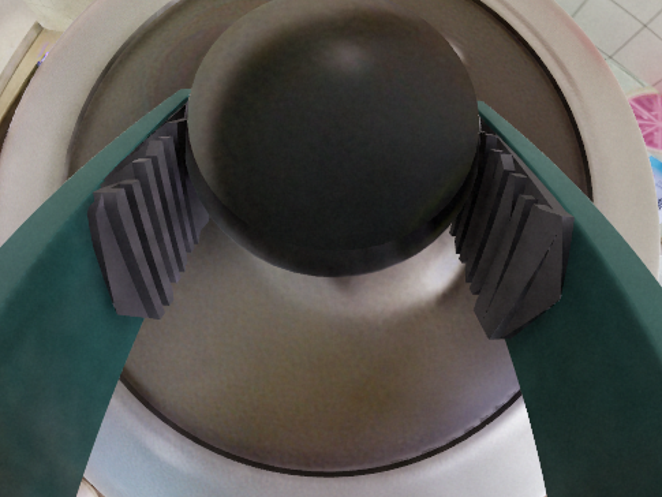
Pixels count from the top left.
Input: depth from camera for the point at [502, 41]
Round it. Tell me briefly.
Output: Maybe 0.10 m.
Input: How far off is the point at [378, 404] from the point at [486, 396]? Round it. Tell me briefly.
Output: About 0.03 m apart.
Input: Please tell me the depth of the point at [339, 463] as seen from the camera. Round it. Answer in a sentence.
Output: It's roughly 0.09 m from the lens.
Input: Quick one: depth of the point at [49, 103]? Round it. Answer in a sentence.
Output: I'd estimate 0.10 m.
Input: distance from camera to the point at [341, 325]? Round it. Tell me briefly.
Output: Roughly 0.09 m from the viewpoint.
